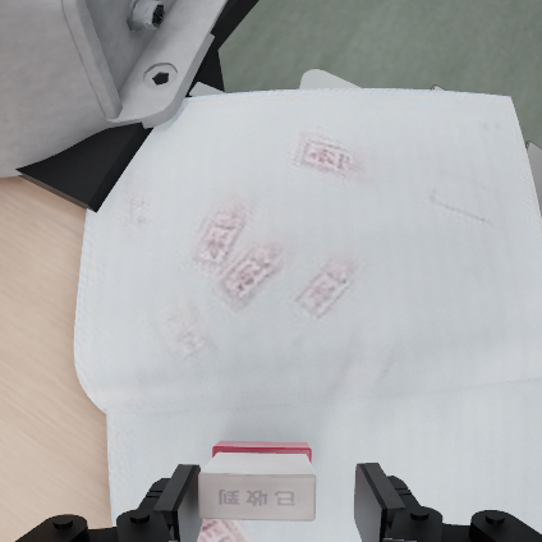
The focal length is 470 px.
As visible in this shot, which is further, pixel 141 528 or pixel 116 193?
pixel 116 193

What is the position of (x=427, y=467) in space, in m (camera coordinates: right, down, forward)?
(0.069, 0.084, 0.184)

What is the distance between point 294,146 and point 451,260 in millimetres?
89

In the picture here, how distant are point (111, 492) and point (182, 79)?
19.2 centimetres

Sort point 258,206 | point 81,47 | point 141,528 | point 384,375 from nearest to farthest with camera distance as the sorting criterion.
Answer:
point 141,528 → point 81,47 → point 384,375 → point 258,206

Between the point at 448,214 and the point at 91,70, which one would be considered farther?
the point at 448,214

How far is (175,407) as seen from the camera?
18.9 cm

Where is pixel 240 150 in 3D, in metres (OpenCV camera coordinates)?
(-0.014, -0.057, 0.218)

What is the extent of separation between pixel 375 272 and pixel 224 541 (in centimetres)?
13.4

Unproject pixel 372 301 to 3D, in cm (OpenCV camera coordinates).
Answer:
(4.3, 1.2, 19.5)

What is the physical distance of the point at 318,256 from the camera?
20.2 centimetres

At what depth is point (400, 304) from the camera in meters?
0.194

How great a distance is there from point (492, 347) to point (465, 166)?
89 mm

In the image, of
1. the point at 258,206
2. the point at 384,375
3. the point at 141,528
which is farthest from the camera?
the point at 258,206

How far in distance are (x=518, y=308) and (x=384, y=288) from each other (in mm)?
64

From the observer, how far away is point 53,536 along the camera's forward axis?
0.086m

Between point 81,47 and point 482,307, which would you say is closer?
point 81,47

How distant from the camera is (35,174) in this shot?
0.203 m

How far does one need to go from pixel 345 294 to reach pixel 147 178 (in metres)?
0.106

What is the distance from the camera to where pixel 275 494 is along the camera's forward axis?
0.122 m

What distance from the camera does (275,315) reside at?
0.194m

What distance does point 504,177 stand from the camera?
21.4 centimetres

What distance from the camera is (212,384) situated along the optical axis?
18.7cm
